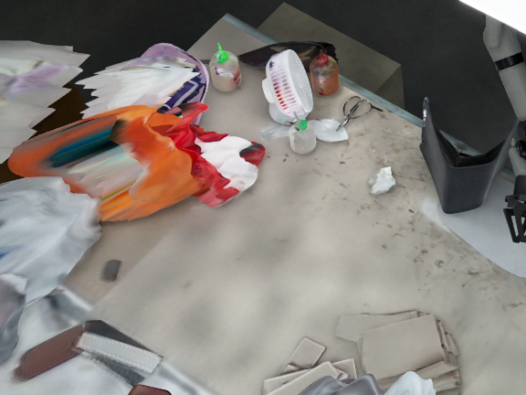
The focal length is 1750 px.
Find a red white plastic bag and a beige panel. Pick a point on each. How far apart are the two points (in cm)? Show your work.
Red white plastic bag: pixel (221, 189), depth ≈ 427.3 cm
Beige panel: pixel (398, 352), depth ≈ 397.0 cm
Difference in the image plane ≈ 56.4 cm
Depth difference = 427.3 - 397.0 = 30.3 cm
Distance = sqrt(difference in the image plane^2 + depth difference^2) = sqrt(56.4^2 + 30.3^2) = 64.0 cm
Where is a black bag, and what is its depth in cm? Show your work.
Pixel: (450, 173)
Edge pixels: (421, 151), (501, 170)
Apparent size = sqrt((501 - 421)^2 + (170 - 151)^2) = 82 px
Actual size ≈ 20.2 cm
Distance = focal length * actual size / apparent size = 1750 * 20.2 / 82 = 431.1 cm
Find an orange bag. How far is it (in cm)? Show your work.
Pixel: (148, 171)
Edge pixels: (89, 117), (126, 219)
Apparent size = sqrt((126 - 89)^2 + (219 - 117)^2) = 109 px
Actual size ≈ 26.5 cm
Distance = focal length * actual size / apparent size = 1750 * 26.5 / 109 = 425.5 cm
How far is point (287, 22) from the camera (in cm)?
501.7
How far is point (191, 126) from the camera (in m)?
4.31
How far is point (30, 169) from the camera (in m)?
4.26
